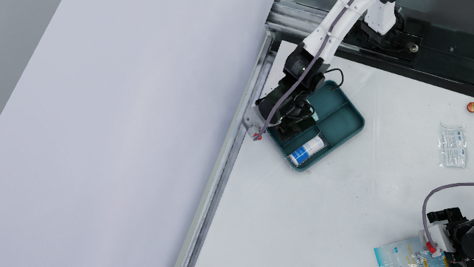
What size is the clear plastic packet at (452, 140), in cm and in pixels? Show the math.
Actual size ≈ 10.9 cm
Edge pixels: (452, 167), (453, 125)
Apparent size = √((453 − 452)² + (167 − 125)²) = 42 px
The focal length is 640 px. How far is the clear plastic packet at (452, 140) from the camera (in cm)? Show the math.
Depth = focal length × actual size ÷ apparent size = 640 × 10.9 ÷ 42 = 166.1 cm
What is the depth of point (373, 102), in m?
1.638
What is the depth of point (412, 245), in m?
1.482
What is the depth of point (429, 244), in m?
1.282
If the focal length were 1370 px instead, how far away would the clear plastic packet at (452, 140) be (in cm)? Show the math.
Depth = focal length × actual size ÷ apparent size = 1370 × 10.9 ÷ 42 = 355.5 cm
